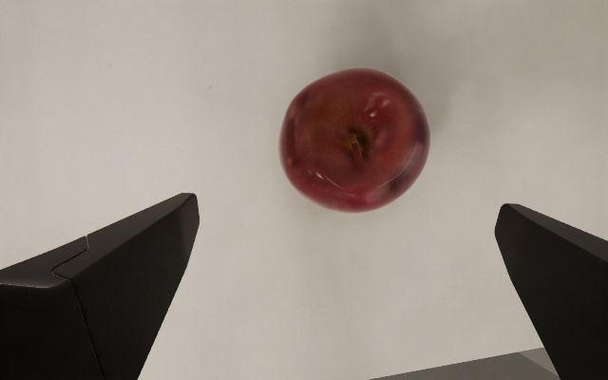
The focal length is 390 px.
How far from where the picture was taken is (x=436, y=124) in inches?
10.19

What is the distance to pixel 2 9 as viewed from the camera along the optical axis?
27.7cm

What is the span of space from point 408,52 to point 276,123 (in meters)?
0.10

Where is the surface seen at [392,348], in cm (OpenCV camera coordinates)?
(5.6, 9.9, 24.5)

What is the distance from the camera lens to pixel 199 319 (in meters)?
0.25

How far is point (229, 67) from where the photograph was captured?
0.27 meters

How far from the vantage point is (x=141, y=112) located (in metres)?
0.27

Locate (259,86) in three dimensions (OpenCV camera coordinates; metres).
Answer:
(-0.030, -0.070, 0.265)

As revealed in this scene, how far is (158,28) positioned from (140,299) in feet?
0.79

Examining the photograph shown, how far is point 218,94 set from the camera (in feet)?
0.87

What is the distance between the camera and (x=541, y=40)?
0.861ft

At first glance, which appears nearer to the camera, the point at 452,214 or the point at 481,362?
the point at 452,214

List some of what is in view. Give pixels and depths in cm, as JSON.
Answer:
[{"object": "red apple", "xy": [362, 123], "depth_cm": 18.6}]

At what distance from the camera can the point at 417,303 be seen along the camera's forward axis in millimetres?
247

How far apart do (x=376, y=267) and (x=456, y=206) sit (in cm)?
6.5

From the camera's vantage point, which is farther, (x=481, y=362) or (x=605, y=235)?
(x=481, y=362)

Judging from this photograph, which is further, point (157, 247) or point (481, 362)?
point (481, 362)

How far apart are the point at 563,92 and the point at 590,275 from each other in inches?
9.04
